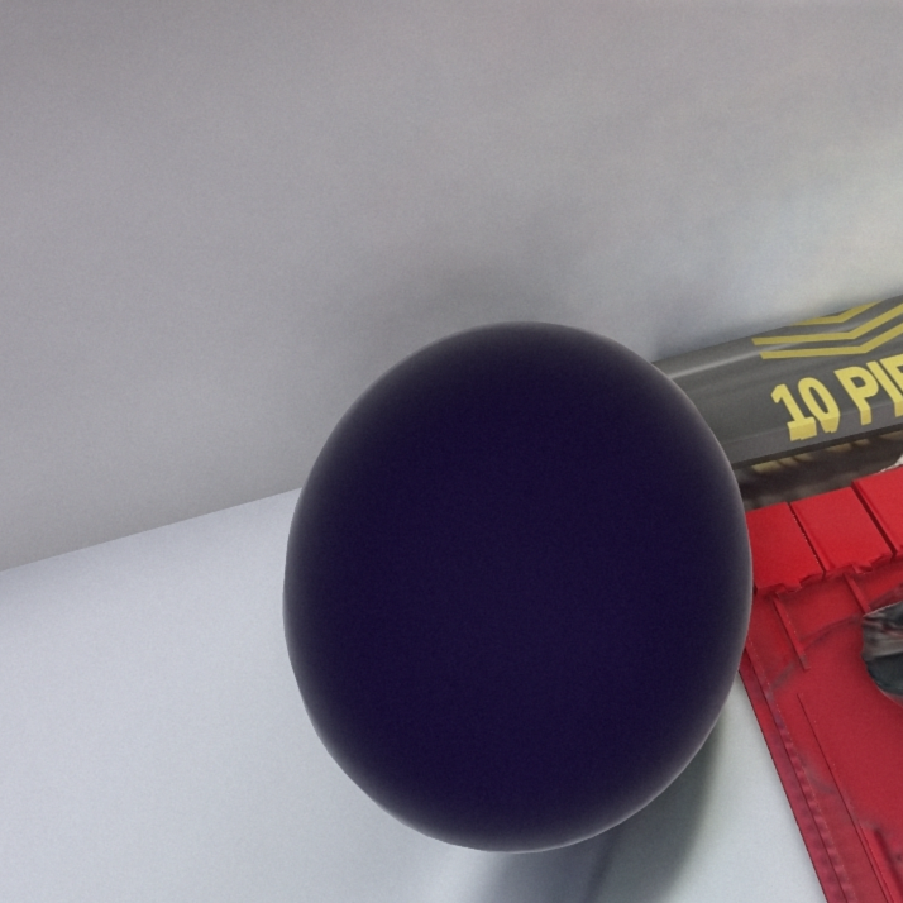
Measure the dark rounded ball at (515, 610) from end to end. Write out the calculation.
Actual size ~ 22.6 cm
Endpoints: (494, 852), (542, 322)
Size in the image = sqrt((542 - 494)**2 + (852 - 322)**2) = 532 px
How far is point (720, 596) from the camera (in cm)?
25.9
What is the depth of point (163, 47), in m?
0.304
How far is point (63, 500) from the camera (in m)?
0.507
